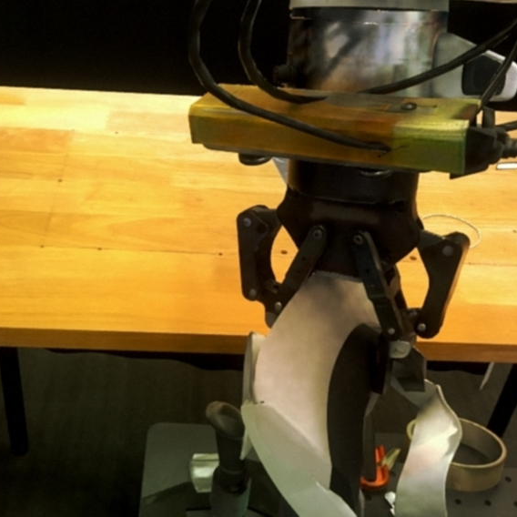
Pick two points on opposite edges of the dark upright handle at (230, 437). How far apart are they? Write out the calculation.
Real size ≈ 7.4 cm
Edge pixels: (224, 402), (239, 489)
Apparent size = √((239 − 224)² + (489 − 402)²) = 88 px
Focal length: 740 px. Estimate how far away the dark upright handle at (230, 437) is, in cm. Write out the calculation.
Depth = focal length × real size / apparent size = 740 × 7.4 / 88 = 62.2 cm
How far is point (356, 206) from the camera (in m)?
0.435
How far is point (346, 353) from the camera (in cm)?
45.9
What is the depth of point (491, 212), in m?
1.008
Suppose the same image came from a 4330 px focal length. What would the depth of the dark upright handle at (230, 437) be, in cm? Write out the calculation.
Depth = focal length × real size / apparent size = 4330 × 7.4 / 88 = 364.1 cm
